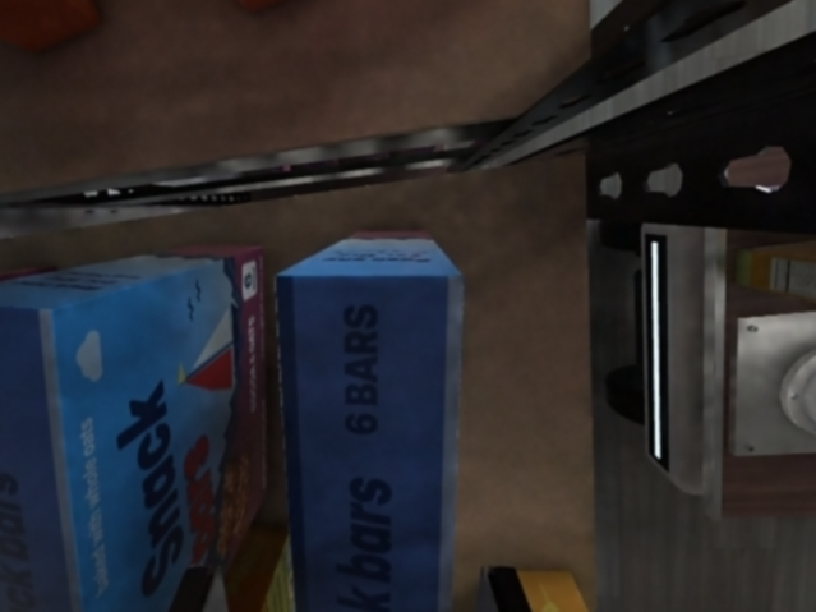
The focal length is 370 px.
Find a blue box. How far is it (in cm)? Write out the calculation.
Position in the image: (388, 414)
Endpoints: (283, 438), (457, 438)
Apparent span = 457 - 283 = 174 px
Real span ≈ 3.7 cm
Depth = focal length · real span / apparent span = 370 · 3.7 / 174 = 7.9 cm
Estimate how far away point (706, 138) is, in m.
0.112
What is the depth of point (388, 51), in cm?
18.7
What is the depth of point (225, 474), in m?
0.181
